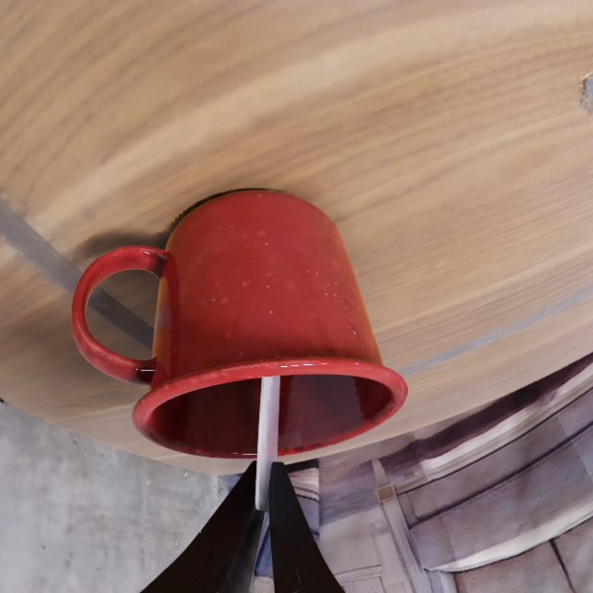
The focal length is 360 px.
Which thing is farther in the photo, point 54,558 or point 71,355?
point 54,558

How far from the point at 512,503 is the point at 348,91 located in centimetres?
56.2

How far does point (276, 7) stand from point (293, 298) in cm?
8.7

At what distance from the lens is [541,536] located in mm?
343

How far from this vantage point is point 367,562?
415mm

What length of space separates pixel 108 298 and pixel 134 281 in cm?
2.2

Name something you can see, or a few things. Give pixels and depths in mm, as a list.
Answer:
- red cup [243, 296]: 97 mm

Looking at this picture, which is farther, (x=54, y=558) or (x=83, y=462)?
(x=83, y=462)

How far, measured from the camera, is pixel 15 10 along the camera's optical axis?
60mm

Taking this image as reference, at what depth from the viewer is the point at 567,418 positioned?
40.1cm

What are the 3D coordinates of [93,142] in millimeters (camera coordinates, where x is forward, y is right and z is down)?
(105, -73, -54)

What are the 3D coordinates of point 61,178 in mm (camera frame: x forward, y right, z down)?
(113, -92, -44)

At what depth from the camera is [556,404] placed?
422 mm

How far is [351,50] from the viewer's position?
0.310 feet

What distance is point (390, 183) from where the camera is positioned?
141mm

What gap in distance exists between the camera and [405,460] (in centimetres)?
48.8

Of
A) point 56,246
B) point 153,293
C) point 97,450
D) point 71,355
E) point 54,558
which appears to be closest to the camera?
point 56,246

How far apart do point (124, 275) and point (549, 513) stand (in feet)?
1.901
